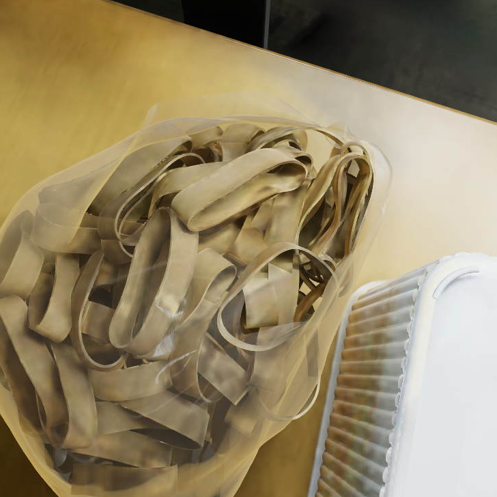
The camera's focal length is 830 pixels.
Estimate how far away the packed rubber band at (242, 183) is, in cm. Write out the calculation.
Real size ≈ 5.4 cm
Edge pixels: (176, 214), (296, 159)
Size in pixels = sqrt((296 - 176)^2 + (214 - 159)^2) = 132 px
Distance from the camera = focal length * real size / size in pixels = 830 * 5.4 / 132 = 34.0 cm
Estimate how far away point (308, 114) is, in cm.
47.9
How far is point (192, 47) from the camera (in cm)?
49.7
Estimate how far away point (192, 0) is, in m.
0.751
